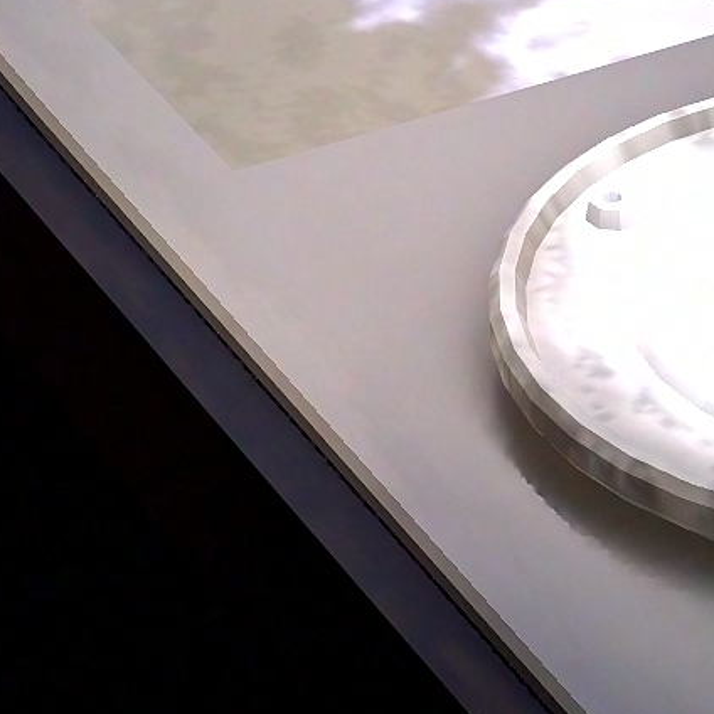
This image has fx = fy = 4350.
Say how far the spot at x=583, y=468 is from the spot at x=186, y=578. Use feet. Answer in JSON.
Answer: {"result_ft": 4.1}
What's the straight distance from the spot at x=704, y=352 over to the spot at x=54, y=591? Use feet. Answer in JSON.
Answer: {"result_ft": 4.1}
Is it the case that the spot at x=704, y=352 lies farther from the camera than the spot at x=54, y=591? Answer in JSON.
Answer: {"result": false}
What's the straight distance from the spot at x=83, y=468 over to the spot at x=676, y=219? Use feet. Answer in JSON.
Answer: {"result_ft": 4.2}
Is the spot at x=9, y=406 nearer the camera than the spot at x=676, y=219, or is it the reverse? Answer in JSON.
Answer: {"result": "spot at x=676, y=219"}
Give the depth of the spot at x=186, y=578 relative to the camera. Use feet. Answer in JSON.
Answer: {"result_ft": 6.0}
